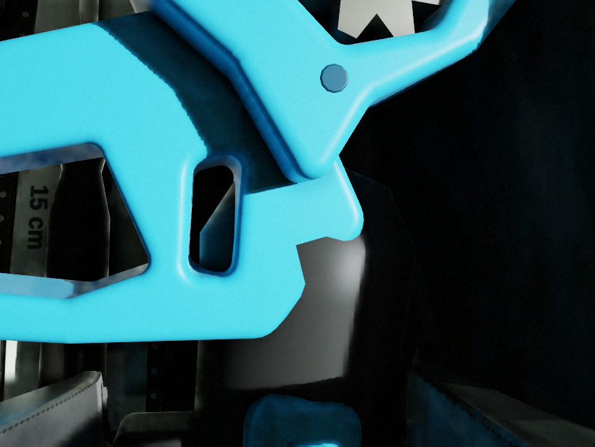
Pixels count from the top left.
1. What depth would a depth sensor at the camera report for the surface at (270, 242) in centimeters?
about 8.7 centimeters
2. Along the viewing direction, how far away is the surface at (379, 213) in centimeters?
about 9.6 centimeters
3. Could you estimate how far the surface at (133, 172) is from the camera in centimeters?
about 8.3 centimeters
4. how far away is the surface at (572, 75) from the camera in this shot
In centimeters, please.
about 8.5 centimeters
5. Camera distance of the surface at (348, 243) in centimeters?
about 8.9 centimeters
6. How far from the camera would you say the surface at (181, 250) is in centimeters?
about 8.5 centimeters
